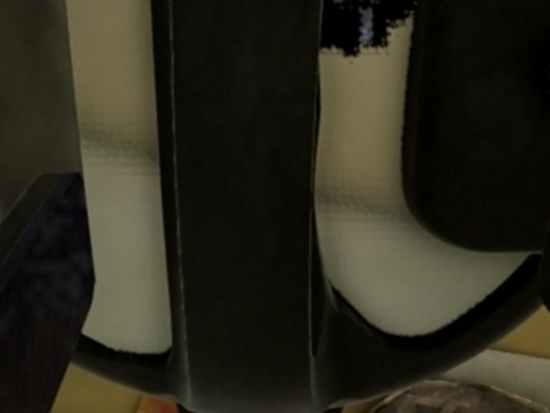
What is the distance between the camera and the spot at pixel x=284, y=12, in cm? 12.2 centimeters
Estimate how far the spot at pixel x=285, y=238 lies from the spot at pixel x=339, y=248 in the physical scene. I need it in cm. 6.7 centimeters
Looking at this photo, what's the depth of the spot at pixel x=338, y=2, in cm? 17.1 centimeters
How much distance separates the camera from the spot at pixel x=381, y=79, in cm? 18.1 centimeters
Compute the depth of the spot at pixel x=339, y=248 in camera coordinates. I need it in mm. 205 millimeters
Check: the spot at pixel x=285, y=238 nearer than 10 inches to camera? Yep
